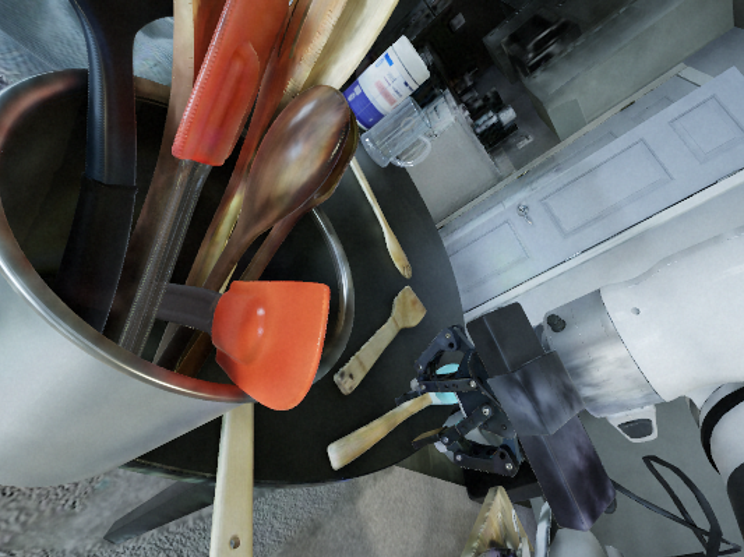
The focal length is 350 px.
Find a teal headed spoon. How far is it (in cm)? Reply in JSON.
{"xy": [339, 450], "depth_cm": 32.9}
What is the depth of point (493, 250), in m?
2.19
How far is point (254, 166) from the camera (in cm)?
15.7
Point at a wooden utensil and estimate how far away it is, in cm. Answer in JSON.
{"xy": [401, 309], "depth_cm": 57.1}
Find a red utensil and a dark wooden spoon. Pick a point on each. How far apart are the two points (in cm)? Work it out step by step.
Red utensil: at (265, 349), depth ~ 10.3 cm
Dark wooden spoon: at (313, 158), depth ~ 14.8 cm
Offset in the image plane ~ 7.1 cm
Depth offset = 14.8 - 10.3 = 4.5 cm
Total distance = sqrt(offset in the image plane**2 + depth offset**2) = sqrt(7.1**2 + 4.5**2) = 8.4 cm
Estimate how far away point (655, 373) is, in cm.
22.1
